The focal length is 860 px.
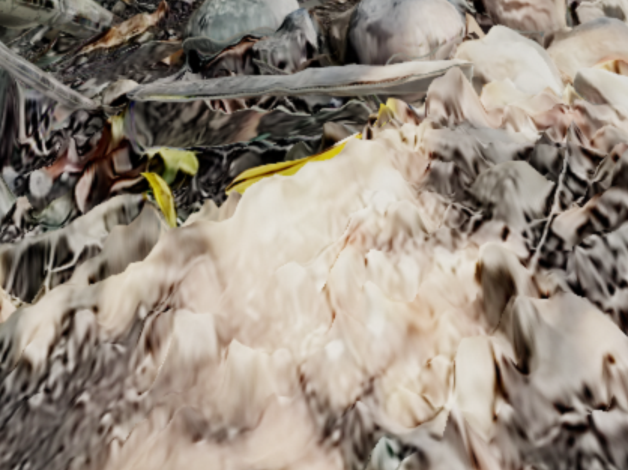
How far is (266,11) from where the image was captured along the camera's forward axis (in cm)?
123.6

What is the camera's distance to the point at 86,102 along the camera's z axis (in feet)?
4.073

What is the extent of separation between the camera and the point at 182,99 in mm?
1101

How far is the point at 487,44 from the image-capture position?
3.457 ft

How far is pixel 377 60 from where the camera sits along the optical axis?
3.640 feet

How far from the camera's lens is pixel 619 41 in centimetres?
110.0

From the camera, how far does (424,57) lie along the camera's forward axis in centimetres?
110.0

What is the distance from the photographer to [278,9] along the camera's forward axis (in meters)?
1.243

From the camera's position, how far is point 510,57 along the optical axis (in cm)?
101.9
